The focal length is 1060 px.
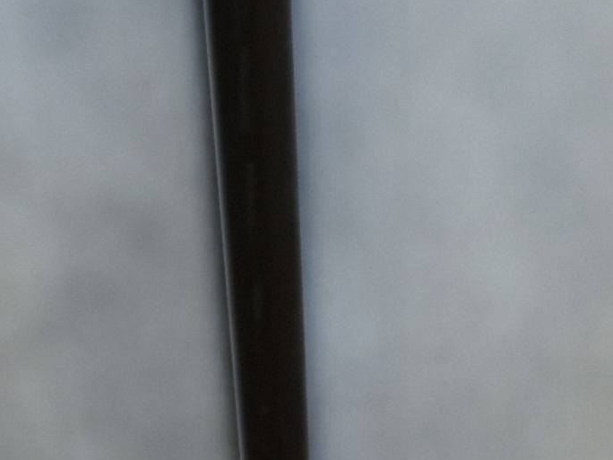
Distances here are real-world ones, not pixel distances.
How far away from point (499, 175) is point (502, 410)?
24mm

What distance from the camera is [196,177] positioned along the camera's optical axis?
9.6 centimetres

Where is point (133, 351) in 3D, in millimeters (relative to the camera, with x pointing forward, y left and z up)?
(101, 16, -12)

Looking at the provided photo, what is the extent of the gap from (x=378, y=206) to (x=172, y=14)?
0.082 feet

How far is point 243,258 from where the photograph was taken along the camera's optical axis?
9.1 centimetres

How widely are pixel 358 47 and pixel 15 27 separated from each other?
29mm

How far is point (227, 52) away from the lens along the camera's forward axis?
0.278 ft

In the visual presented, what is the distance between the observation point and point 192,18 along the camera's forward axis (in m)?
0.091

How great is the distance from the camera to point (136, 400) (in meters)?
0.103

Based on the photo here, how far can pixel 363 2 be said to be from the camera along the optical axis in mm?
90

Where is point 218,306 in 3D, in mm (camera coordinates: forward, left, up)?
(100, 8, -7)

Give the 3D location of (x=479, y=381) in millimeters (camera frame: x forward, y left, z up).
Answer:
(103, -17, -15)

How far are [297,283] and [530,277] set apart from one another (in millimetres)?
23

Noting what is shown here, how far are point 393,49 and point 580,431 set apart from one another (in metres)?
0.043

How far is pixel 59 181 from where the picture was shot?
9.6 cm

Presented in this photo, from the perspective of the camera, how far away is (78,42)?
9.1 cm

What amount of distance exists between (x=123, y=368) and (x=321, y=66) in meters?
0.035

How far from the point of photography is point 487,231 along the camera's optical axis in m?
0.098
